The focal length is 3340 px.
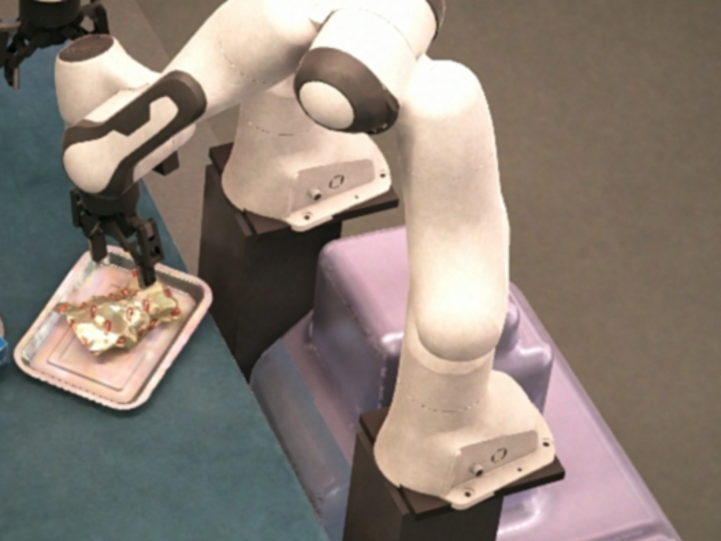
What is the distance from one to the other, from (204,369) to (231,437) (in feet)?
0.385

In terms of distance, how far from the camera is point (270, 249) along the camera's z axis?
4.404 metres

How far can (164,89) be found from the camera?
3.779 meters

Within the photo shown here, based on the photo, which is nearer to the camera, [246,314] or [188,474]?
[188,474]

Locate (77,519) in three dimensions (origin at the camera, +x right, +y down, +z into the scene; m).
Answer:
(-0.340, 0.299, 4.006)

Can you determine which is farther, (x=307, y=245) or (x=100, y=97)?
(x=307, y=245)

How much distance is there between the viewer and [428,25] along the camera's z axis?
12.104 feet

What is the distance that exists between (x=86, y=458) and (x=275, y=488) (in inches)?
9.20

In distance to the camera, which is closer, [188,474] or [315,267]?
[188,474]

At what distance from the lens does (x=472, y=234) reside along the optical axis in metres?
3.763

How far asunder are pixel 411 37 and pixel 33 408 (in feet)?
2.557

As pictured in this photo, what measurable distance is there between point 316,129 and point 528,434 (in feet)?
1.691

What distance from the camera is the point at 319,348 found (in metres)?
4.413

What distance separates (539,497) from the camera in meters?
4.551

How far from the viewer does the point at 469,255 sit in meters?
3.771

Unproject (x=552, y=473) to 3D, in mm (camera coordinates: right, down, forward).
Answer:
(235, 249, 4107)

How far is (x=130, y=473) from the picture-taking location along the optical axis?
4.064 meters
